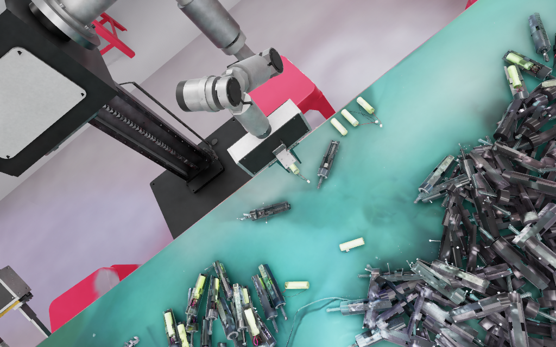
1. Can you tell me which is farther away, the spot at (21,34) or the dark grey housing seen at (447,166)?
The dark grey housing seen at (447,166)
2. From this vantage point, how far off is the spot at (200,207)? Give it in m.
Approximately 1.450 meters
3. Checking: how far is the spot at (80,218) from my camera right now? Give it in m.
Approximately 2.140 meters
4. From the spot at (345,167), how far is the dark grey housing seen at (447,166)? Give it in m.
Approximately 0.213 meters
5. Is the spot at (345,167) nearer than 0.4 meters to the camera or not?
No
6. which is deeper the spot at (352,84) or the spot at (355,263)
The spot at (352,84)
